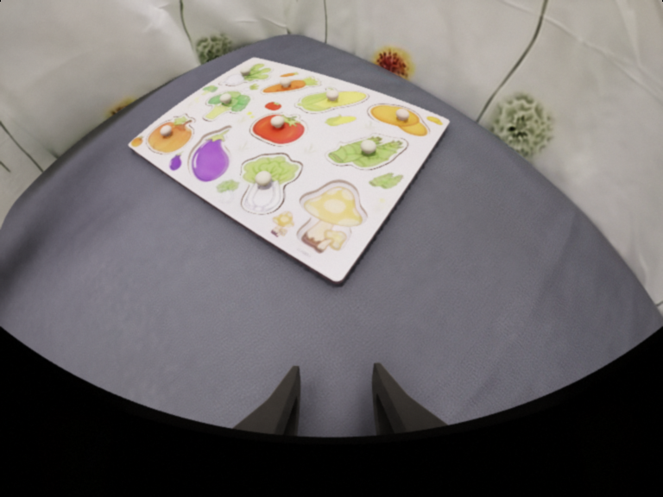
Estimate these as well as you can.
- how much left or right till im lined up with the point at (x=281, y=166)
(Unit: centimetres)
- 4.5 cm left
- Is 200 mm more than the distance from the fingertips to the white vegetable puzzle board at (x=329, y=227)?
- yes
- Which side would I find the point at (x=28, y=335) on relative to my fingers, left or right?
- left
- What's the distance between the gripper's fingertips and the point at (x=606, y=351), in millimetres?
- 253 mm
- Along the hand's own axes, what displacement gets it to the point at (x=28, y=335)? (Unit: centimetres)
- 31.0 cm left; 3.8 cm down; 1.9 cm forward
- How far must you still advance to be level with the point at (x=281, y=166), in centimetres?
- 15.1 cm
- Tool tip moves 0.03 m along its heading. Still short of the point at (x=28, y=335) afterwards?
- no
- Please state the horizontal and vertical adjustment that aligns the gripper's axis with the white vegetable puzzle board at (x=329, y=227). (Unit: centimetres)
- 0.4 cm left; 3.9 cm up
